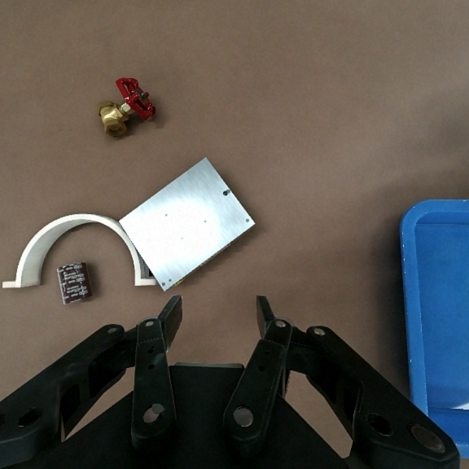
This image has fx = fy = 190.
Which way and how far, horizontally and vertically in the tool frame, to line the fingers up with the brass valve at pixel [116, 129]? 6.2 inches left; 7.5 inches up.
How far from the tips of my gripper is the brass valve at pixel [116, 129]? ~11.1 inches.
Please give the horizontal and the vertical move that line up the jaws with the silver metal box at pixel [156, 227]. 3.1 inches left; 2.2 inches up.
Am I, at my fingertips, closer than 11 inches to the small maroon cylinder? Yes.
